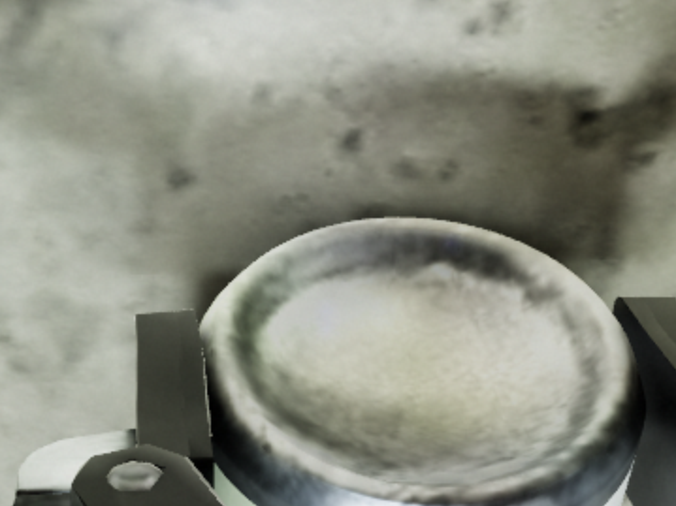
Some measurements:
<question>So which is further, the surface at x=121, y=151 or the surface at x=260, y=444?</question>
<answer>The surface at x=121, y=151.</answer>
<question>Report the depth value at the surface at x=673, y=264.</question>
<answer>0.193m.</answer>
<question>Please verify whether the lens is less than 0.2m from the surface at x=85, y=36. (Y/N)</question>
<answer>Y.</answer>
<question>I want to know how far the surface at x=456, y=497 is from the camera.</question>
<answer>0.142m.</answer>
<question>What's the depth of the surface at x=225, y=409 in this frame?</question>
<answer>0.151m.</answer>
